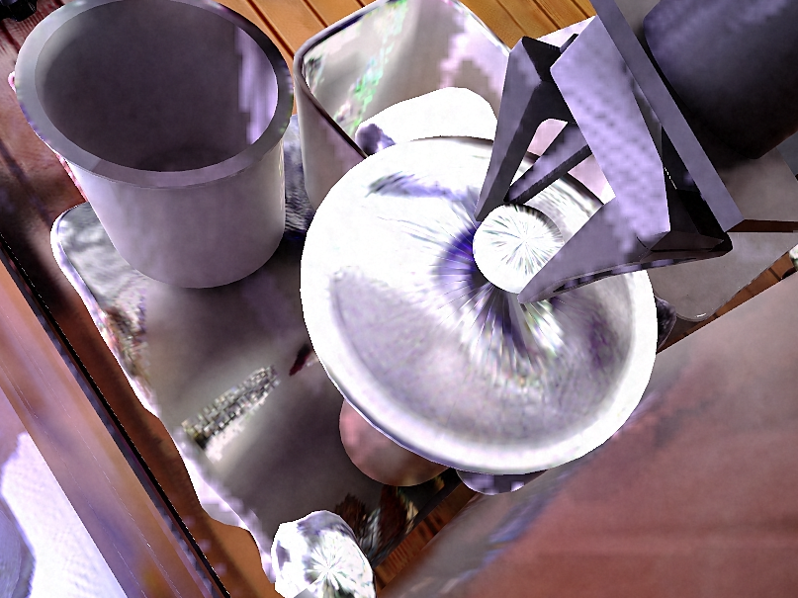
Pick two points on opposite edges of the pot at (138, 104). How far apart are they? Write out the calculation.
True span ≈ 18.4 cm
Edge pixels: (83, 190), (280, 53)
Apparent span = √((280 - 83)² + (190 - 53)²) = 240 px
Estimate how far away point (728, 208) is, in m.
0.146
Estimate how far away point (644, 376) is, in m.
0.282
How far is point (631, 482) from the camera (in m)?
0.329
